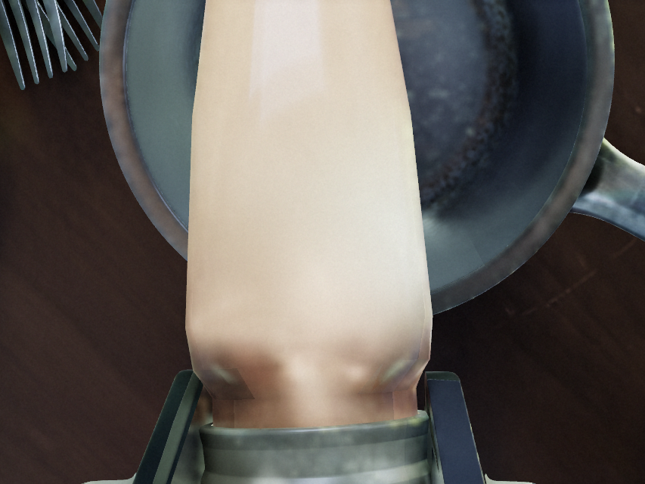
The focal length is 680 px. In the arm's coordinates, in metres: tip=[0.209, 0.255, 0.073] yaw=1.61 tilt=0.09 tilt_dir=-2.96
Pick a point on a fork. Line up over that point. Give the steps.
Fork: at (93, 41)
Where the gripper would land: (324, 379)
Gap right in the picture ≈ -0.096 m
Gap up in the picture ≈ 0.067 m
Picture right, in the arm's axes = (cos(yaw), sin(yaw)) = (cos(1.61), sin(1.61)) = (-0.039, 0.999)
Picture up, in the arm's axes = (-sin(yaw), cos(yaw)) = (-0.999, -0.039)
Move = gap right × picture right + gap up × picture up = -0.096 × (-0.039, 0.999) + 0.067 × (-0.999, -0.039) = (-0.063, -0.099) m
Goal = tip + move = (0.209, 0.255) + (-0.063, -0.099) = (0.146, 0.156) m
Distance to move = √((-0.063)² + (-0.099)²) = 0.117 m
Lined up to begin with (within 0.02 m)? 0.117 ≥ 0.02, so no
